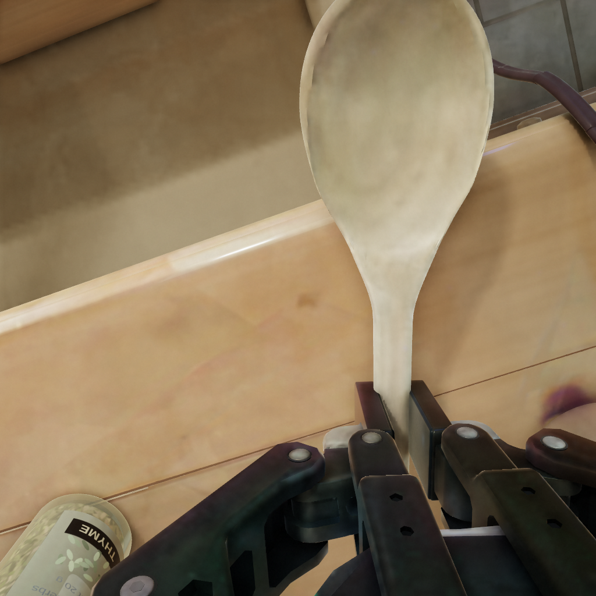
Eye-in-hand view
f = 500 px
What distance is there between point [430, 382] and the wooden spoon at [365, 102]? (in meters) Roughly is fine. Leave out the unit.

0.11

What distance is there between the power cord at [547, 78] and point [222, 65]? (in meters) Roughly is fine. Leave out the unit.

0.28

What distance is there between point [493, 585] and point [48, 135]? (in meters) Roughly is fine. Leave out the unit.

0.45

